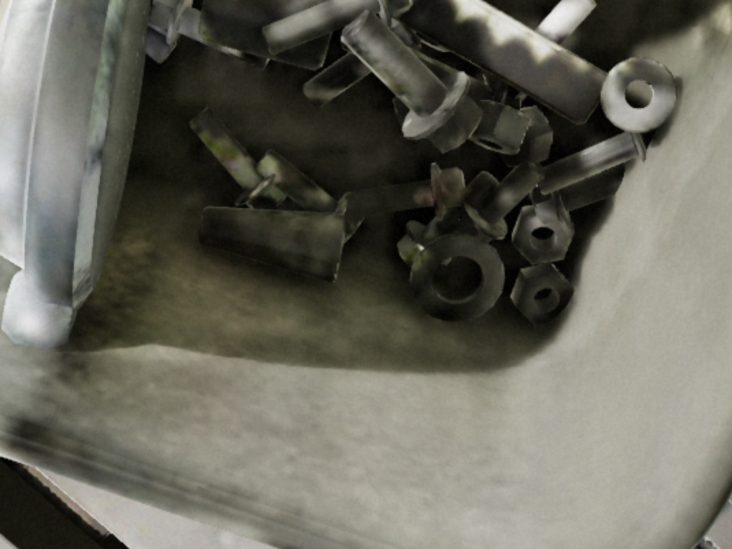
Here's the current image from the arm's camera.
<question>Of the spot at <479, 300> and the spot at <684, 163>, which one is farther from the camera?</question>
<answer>spot at <479, 300></answer>
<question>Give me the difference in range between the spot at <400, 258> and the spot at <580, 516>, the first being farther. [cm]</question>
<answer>4.2</answer>
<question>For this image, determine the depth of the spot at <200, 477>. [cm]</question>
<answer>14.5</answer>
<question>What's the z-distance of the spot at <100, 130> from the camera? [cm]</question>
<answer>13.8</answer>
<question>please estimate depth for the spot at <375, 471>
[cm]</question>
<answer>15.4</answer>
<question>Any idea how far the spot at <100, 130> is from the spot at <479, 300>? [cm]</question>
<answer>6.9</answer>
